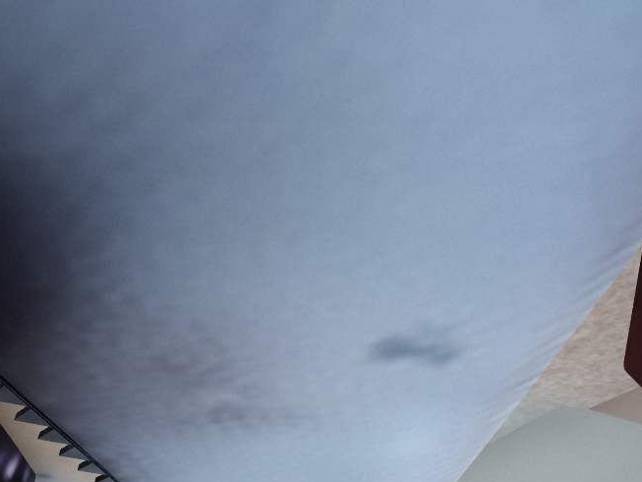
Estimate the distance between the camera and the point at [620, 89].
43 mm.

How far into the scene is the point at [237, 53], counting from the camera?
40 mm.

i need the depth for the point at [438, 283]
61 mm.

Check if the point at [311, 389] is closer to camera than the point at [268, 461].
Yep.

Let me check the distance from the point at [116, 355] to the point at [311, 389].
27 mm.

